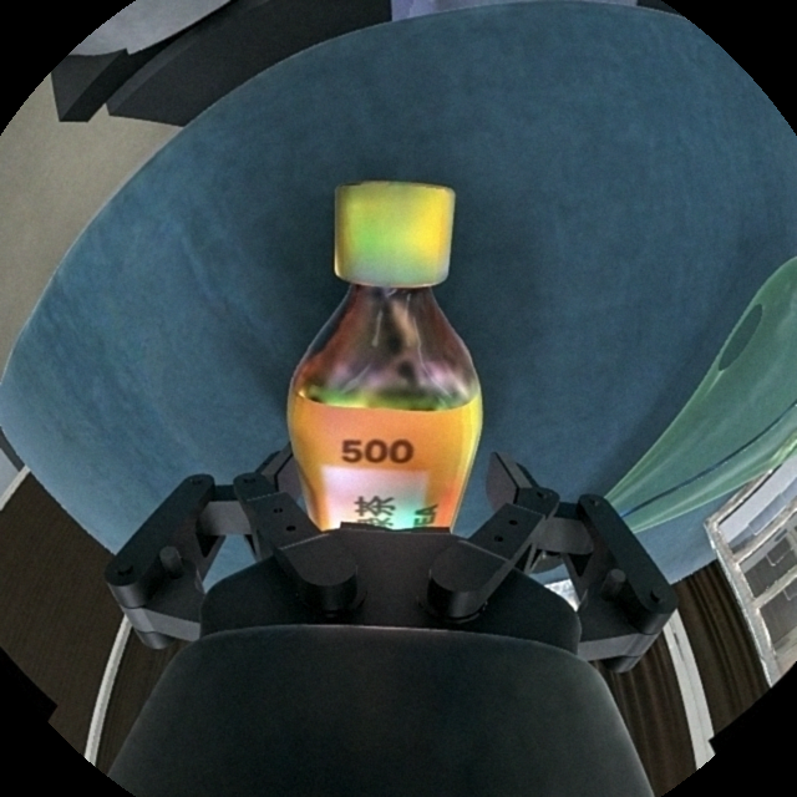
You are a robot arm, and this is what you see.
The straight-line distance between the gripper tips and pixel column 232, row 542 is 18.5 cm.
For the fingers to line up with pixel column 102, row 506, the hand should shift 30.4 cm left.
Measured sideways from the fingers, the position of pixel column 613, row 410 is 12.1 cm right.
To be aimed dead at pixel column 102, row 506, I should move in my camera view down.
